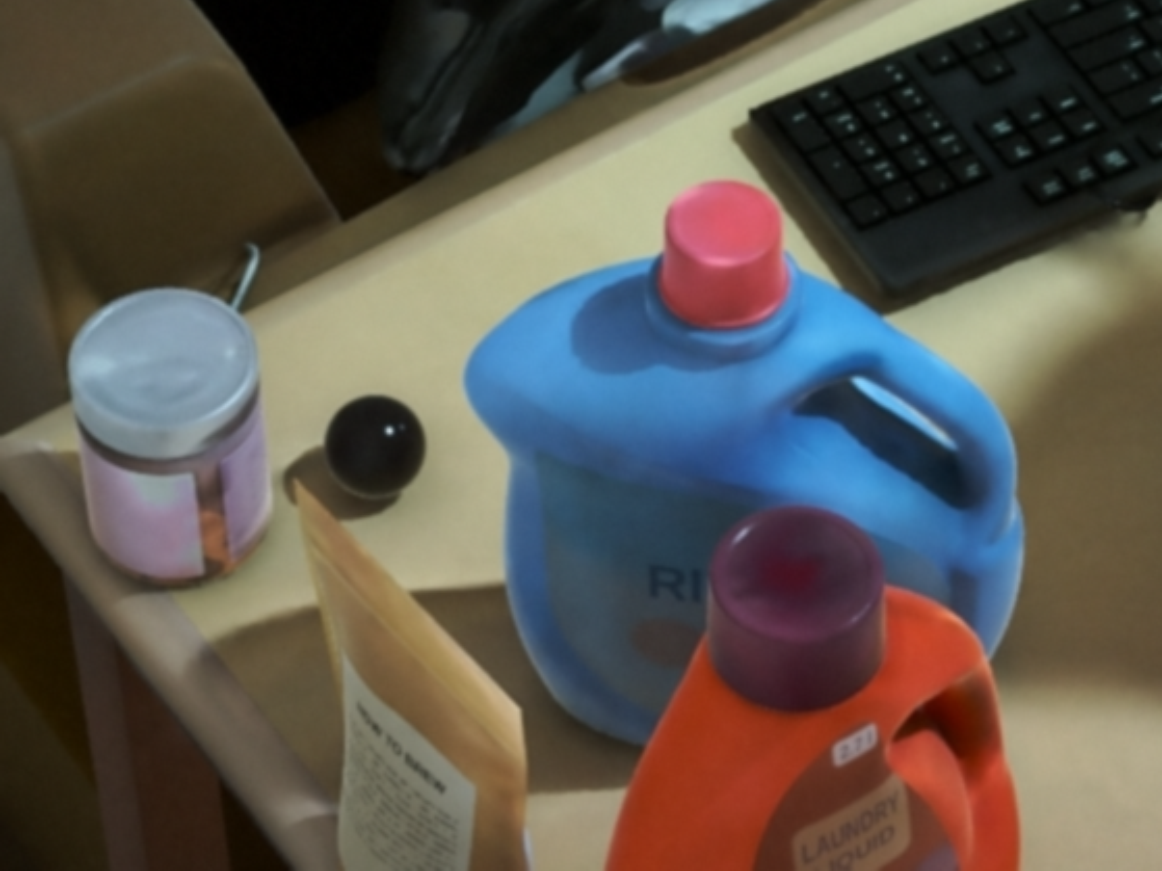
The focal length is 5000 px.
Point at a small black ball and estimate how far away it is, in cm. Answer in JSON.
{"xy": [360, 452], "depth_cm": 233.3}
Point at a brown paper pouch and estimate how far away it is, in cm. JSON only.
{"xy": [450, 726], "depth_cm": 207.2}
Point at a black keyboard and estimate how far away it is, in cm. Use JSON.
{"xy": [1057, 144], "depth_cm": 248.4}
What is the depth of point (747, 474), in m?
2.118
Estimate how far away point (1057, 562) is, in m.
2.335
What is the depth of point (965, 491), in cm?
218.6
